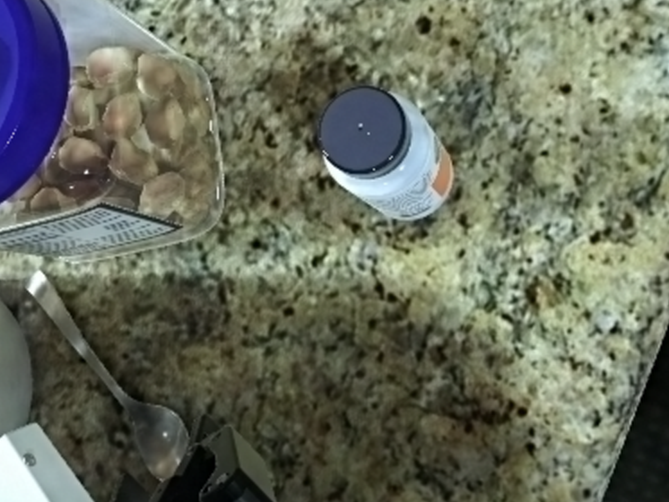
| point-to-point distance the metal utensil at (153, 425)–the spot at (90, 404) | 1.8 in |
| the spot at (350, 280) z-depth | 17.4 in |
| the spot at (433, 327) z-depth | 16.8 in |
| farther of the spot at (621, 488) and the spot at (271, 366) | the spot at (621, 488) |
